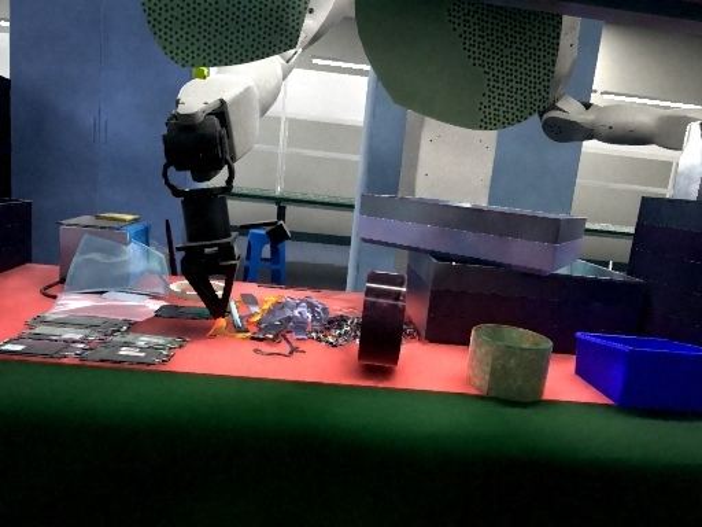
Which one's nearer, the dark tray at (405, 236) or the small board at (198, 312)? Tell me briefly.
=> The small board.
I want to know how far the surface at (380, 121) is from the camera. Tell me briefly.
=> 2.056 m or so.
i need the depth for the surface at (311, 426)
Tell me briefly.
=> Close to 0.461 m.
